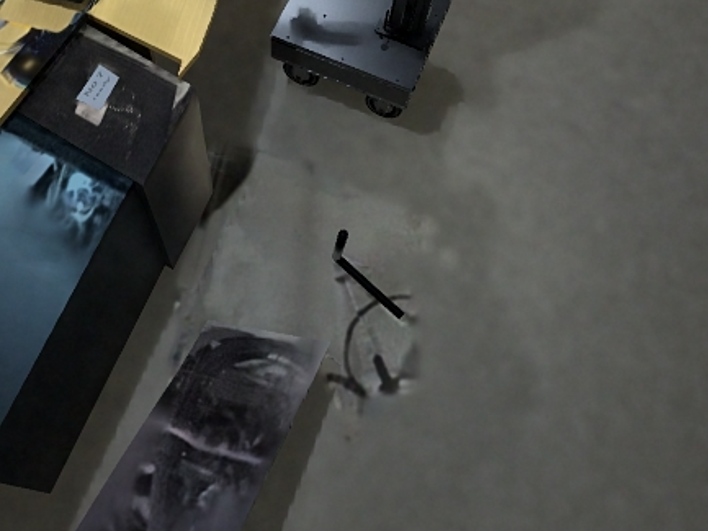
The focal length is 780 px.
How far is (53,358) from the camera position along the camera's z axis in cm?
204.7

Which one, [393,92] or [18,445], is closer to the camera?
[18,445]

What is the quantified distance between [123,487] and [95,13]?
137.2 centimetres

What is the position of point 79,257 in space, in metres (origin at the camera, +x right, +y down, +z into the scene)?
(-0.720, -0.023, 2.033)

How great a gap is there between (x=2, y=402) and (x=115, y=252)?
51.2 cm

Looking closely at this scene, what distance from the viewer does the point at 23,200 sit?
2.07 meters

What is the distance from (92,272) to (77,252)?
0.07 m

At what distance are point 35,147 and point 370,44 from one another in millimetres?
1211

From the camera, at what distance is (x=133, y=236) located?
2300 mm

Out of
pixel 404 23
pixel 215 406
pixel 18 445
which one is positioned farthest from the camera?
pixel 404 23

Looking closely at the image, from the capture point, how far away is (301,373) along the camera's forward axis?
8.191 ft

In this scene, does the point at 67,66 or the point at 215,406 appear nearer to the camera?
the point at 67,66

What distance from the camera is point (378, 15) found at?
9.124ft

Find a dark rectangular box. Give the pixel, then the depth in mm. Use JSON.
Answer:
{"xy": [167, 170], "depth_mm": 2272}

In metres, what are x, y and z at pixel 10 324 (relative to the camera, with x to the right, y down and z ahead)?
(-0.863, 0.146, 1.957)

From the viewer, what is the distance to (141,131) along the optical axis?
216.1 centimetres

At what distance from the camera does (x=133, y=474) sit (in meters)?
2.28

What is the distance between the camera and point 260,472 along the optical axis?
2323 millimetres
